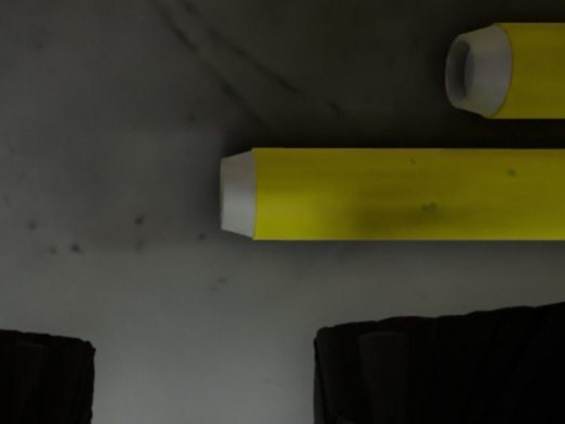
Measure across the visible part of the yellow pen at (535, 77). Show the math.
Real size ≈ 1.5 cm
Edges: (535, 22), (535, 118)
Size in the image = 118 - 22 = 96 px
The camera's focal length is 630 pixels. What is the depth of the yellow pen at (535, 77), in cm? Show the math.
Distance = focal length * real size / size in the image = 630 * 1.5 / 96 = 9.8 cm
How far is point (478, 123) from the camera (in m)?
0.112
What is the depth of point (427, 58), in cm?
11.1
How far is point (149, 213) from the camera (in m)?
0.114
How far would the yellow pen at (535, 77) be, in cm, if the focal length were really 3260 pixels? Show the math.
Distance = focal length * real size / size in the image = 3260 * 1.5 / 96 = 50.9 cm
